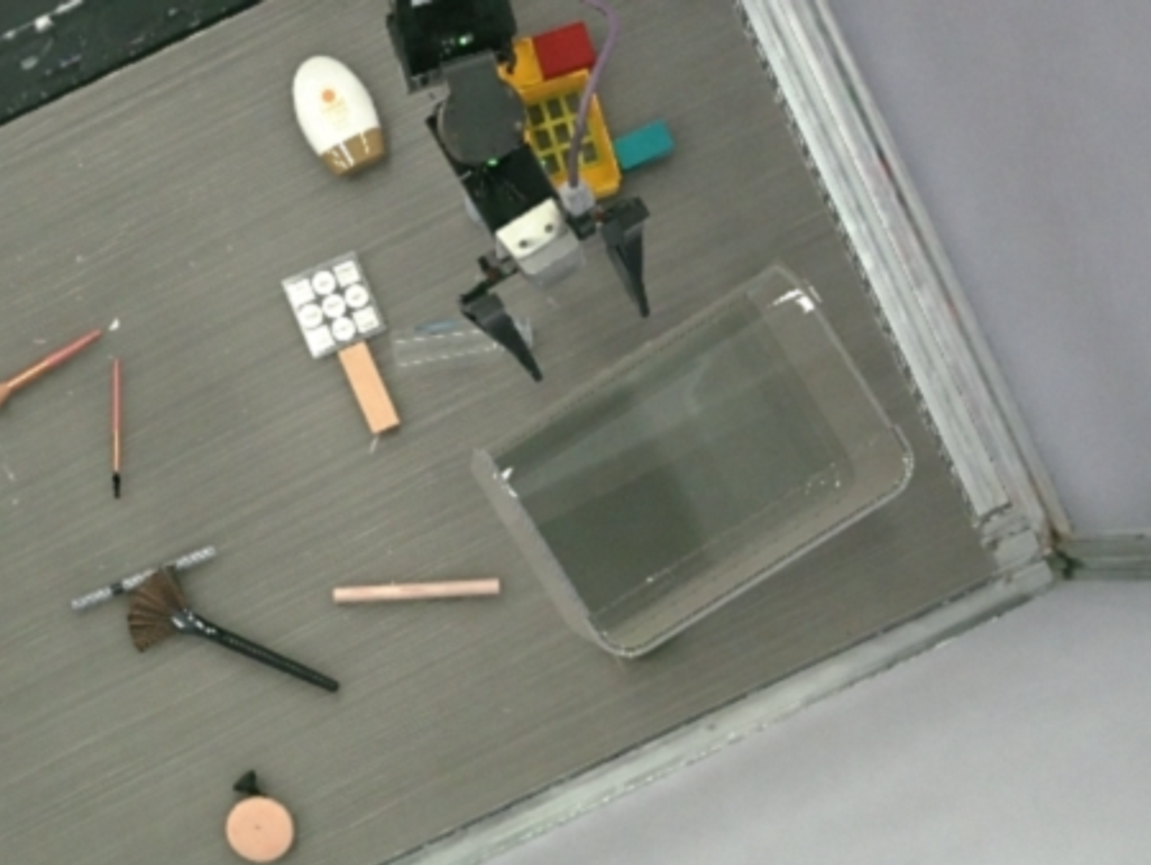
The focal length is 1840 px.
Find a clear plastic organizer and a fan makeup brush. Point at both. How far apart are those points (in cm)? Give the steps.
Clear plastic organizer: pixel (740, 449), depth ≈ 123.5 cm
Fan makeup brush: pixel (154, 612), depth ≈ 154.9 cm
Gap in the image plane ≈ 45.6 cm
Depth gap = 154.9 − 123.5 = 31.4 cm
Straight-line distance = √(gap in the image plane² + depth gap²) = √(45.6² + 31.4²) = 55.4 cm
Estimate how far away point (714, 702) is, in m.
1.56
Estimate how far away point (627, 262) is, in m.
1.33
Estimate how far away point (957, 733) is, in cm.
121.0
